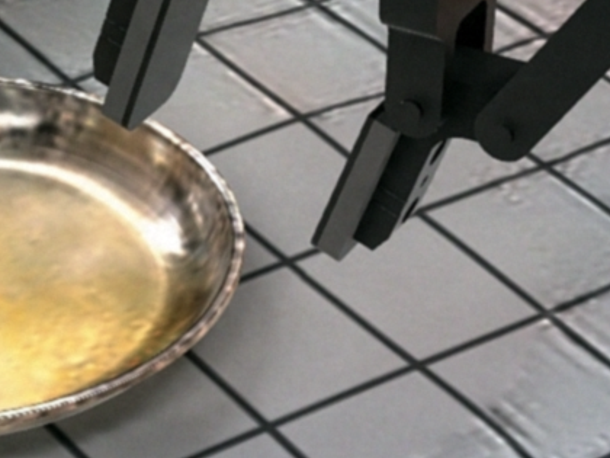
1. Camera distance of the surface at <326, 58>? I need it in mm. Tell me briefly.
It's roughly 756 mm from the lens.
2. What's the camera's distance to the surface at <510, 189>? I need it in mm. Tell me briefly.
About 709 mm.
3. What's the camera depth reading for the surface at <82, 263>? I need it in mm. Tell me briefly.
679 mm.
